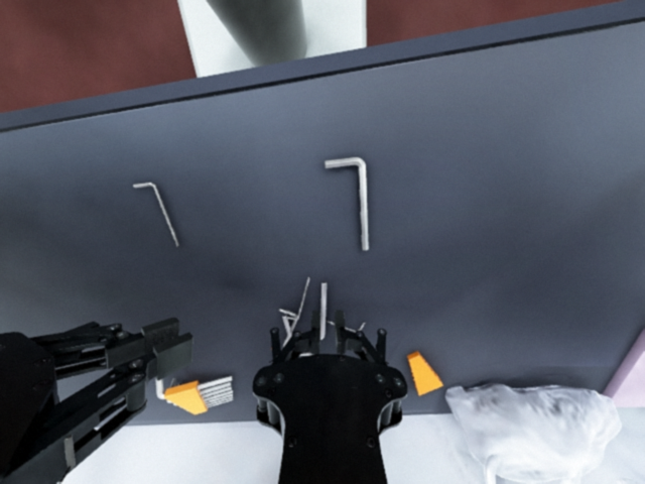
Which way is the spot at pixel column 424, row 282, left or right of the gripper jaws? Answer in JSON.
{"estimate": "right"}
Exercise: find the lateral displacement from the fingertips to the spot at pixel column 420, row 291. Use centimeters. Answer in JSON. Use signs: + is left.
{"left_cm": -9.5}
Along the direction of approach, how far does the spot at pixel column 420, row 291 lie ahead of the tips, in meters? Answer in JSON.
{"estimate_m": 0.022}
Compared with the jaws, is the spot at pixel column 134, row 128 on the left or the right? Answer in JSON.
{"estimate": "left"}
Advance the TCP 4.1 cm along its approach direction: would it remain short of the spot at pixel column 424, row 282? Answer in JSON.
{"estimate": false}
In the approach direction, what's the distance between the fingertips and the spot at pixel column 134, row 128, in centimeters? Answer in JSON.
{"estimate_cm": 2.4}
